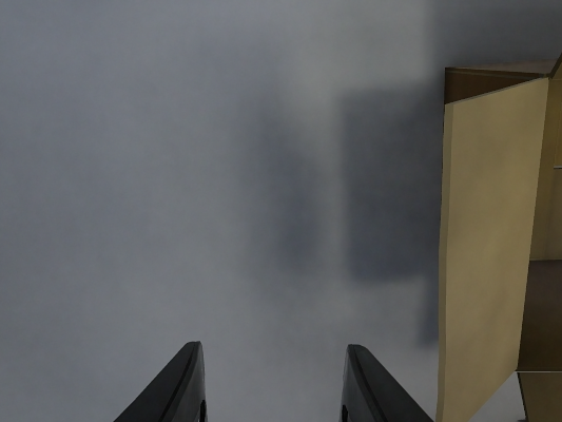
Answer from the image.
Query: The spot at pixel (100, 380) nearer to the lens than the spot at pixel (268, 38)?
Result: no
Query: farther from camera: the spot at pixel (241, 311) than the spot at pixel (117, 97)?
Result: yes
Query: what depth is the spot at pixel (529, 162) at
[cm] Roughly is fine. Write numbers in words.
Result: sixteen centimetres
